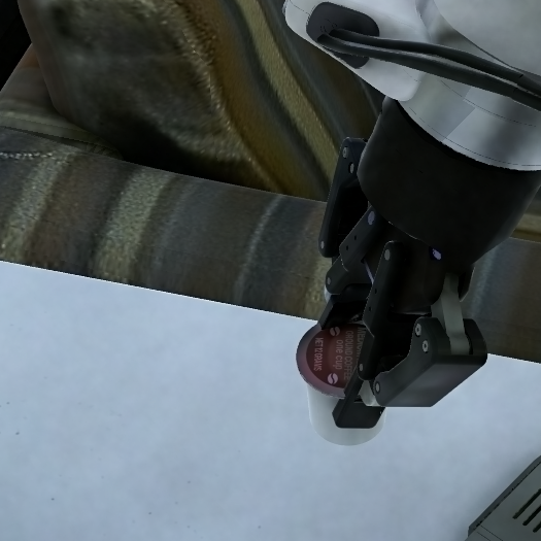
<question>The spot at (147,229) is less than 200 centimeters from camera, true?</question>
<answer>yes</answer>
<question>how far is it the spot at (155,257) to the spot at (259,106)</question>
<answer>about 14.7 centimeters</answer>
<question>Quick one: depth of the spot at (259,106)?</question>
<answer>about 126.0 centimeters</answer>
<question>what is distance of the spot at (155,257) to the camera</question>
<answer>about 118.2 centimeters</answer>
